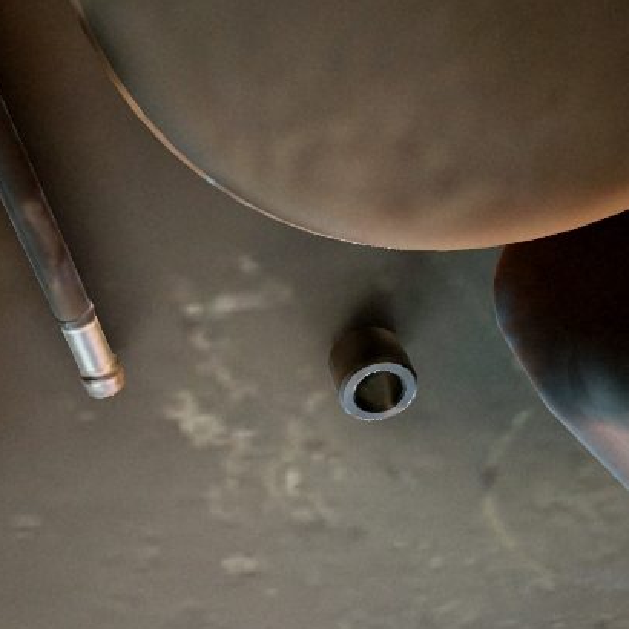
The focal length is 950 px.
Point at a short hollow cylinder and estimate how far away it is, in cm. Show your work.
Position in the image: (373, 362)
Endpoints: (354, 329), (389, 416)
Apparent size = √((389 - 354)² + (416 - 329)²) = 94 px
True size ≈ 3.1 cm
Depth = focal length × true size / apparent size = 950 × 3.1 / 94 = 31.3 cm
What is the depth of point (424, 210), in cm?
14.2
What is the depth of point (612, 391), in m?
0.190
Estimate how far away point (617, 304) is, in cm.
18.9
